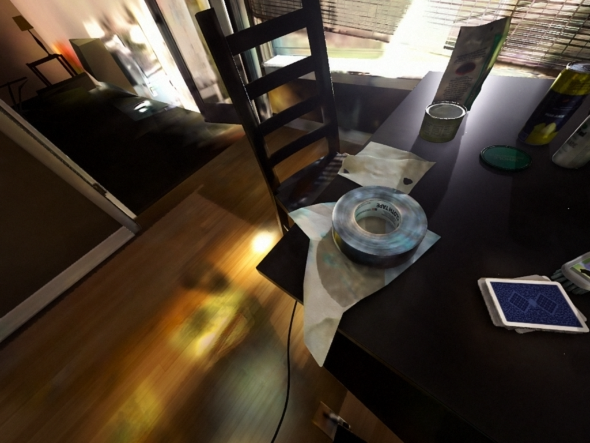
[request] How far is the white napkin located at 335,288 from me, looking through this camera, in cm? Answer in JSON.
[reply] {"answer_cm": 34.9}
[request] Along the viewing direction, how far away is the tall can located at 552,117, in cm? Answer in JSON.
[reply] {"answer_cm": 44.0}
[request] Which one is closer up, the chair located at 311,187 or the point at 555,407? Answer in JSON.
[reply] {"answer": "point at 555,407"}
[request] Would you say the point at 527,145 or the point at 516,310 is farther from the camera? Answer in JSON.
[reply] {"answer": "point at 527,145"}
[request] How far into the scene is the point at 469,241, counting from the camera, in cm? Answer in JSON.
[reply] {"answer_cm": 37.3}
[request] Is the point at 454,101 nearer the camera than the point at 12,146 is? Answer in JSON.
[reply] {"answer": true}
[request] quick q: the point at 575,424 under 50 centimeters from the cam? Answer in JSON.
[reply] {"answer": true}
